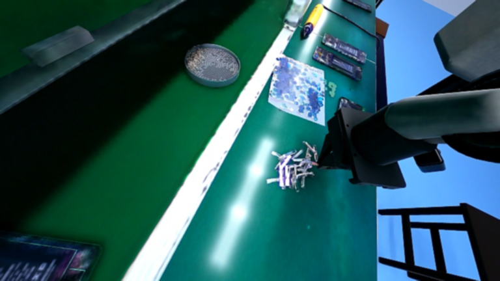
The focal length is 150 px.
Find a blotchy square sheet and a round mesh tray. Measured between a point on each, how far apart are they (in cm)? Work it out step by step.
Blotchy square sheet: at (303, 89), depth: about 39.0 cm
Round mesh tray: at (207, 56), depth: about 35.3 cm
Difference across the image: about 24.3 cm
Depth difference = 39.0 - 35.3 = 3.7 cm
Straight-line distance = sqrt(difference across the image^2 + depth difference^2) = sqrt(24.3^2 + 3.7^2) = 24.6 cm
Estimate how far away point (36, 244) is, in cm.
16.8
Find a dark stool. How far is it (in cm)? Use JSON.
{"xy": [483, 227], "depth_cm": 68.4}
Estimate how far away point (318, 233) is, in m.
0.25
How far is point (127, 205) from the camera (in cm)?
20.7
